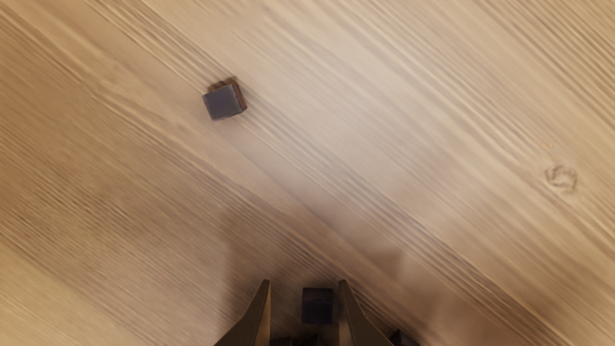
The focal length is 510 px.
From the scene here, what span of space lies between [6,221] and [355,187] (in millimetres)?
139

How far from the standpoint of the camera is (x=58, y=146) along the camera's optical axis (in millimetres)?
194

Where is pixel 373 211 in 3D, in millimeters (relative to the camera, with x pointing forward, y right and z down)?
(196, 25, 15)

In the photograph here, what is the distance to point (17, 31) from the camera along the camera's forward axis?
183 mm

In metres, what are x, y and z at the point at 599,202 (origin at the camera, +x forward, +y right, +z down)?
(0.191, 0.110, 0.011)

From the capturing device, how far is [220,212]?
0.650ft

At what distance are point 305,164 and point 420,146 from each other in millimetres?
43

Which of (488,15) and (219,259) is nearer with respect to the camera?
(488,15)

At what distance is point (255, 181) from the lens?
194mm

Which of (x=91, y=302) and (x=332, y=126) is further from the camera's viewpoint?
(x=91, y=302)

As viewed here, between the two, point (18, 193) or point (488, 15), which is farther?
point (18, 193)

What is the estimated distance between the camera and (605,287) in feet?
0.656

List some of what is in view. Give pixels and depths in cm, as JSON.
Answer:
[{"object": "dark block", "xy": [231, 98], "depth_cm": 17.6}, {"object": "black block", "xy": [321, 306], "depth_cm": 19.7}]

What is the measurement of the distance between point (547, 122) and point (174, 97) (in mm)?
136

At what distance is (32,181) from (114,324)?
0.222 feet

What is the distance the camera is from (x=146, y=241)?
0.665 feet

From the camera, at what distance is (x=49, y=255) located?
8.11 inches

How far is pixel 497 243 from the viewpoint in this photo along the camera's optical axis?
19.7cm
